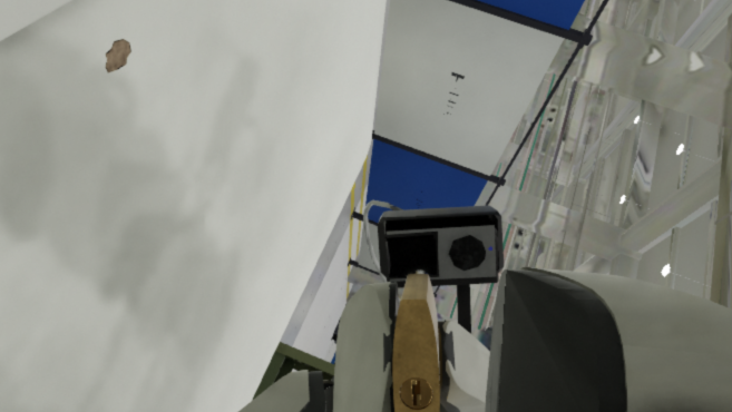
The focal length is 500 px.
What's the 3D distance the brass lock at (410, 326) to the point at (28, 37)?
15 centimeters
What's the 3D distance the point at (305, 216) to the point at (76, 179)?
39 centimeters
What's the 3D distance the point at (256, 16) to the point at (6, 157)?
17 centimeters
